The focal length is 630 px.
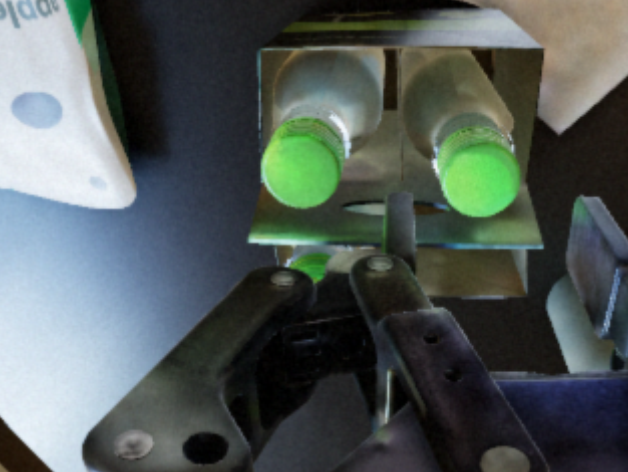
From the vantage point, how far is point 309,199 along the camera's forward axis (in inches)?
7.89

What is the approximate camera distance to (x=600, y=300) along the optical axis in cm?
13.5

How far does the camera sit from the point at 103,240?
0.414 metres

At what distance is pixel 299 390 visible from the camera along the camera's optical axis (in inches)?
4.93

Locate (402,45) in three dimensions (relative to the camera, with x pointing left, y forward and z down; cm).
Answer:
(-3.3, 22.9, -7.2)

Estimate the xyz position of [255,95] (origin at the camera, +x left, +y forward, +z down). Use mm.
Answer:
(34, 356, -80)

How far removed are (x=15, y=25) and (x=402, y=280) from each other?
305mm

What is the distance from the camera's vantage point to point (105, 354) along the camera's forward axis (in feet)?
1.515

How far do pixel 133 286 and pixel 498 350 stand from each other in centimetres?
25.5

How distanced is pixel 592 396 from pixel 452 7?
275mm

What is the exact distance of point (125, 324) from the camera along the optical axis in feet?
1.461

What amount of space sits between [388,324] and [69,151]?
0.304 metres

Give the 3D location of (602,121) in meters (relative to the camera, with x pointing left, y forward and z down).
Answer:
(-0.168, 0.338, -0.065)

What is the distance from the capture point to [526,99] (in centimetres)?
24.6

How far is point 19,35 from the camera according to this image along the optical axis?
32.4 cm

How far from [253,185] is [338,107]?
6.37 inches

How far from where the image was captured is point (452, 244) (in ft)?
0.657
